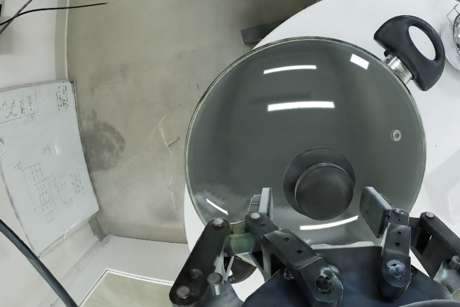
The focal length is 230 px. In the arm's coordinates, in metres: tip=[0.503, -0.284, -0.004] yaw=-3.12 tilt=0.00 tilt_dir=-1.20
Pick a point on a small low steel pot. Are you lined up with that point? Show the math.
Small low steel pot: at (456, 59)
Spot straight below the gripper: (313, 186)
Error right in the picture ≈ 0.246 m
Error up in the picture ≈ 0.149 m
Picture right, in the arm's axes = (cos(yaw), sin(yaw)) = (cos(-3.12), sin(-3.12)) = (-1.000, -0.022)
Picture up, in the arm's axes = (-sin(yaw), cos(yaw)) = (0.022, -1.000)
Move = error right · picture right + error up · picture up = 0.246 · (-1.000, -0.022) + 0.149 · (0.022, -1.000) = (-0.243, -0.154) m
Target = tip + move = (0.503, -0.284) + (-0.243, -0.154) = (0.260, -0.438) m
Length of the move = √((-0.243)² + (-0.154)²) = 0.288 m
Lined up (within 0.02 m)? 0.288 ≥ 0.02, so no
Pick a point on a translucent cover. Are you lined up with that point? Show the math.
Translucent cover: at (446, 196)
Spot straight below the gripper: (313, 186)
Error right in the picture ≈ 0.227 m
Error up in the picture ≈ -0.055 m
Picture right, in the arm's axes = (cos(yaw), sin(yaw)) = (cos(-3.12), sin(-3.12)) = (-1.000, -0.022)
Picture up, in the arm's axes = (-sin(yaw), cos(yaw)) = (0.022, -1.000)
Move = error right · picture right + error up · picture up = 0.227 · (-1.000, -0.022) + (-0.055) · (0.022, -1.000) = (-0.228, 0.050) m
Target = tip + move = (0.503, -0.284) + (-0.228, 0.050) = (0.275, -0.234) m
Length of the move = √((-0.228)² + 0.050²) = 0.233 m
Lined up (within 0.02 m)? 0.233 ≥ 0.02, so no
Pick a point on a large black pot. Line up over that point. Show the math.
Large black pot: at (399, 39)
Spot straight below the gripper: (313, 186)
Error right in the picture ≈ 0.087 m
Error up in the picture ≈ 0.133 m
Picture right, in the arm's axes = (cos(yaw), sin(yaw)) = (cos(-3.12), sin(-3.12)) = (-1.000, -0.022)
Picture up, in the arm's axes = (-sin(yaw), cos(yaw)) = (0.022, -1.000)
Move = error right · picture right + error up · picture up = 0.087 · (-1.000, -0.022) + 0.133 · (0.022, -1.000) = (-0.084, -0.135) m
Target = tip + move = (0.503, -0.284) + (-0.084, -0.135) = (0.419, -0.419) m
Length of the move = √((-0.084)² + (-0.135)²) = 0.159 m
Lined up to begin with (within 0.02 m)? 0.159 ≥ 0.02, so no
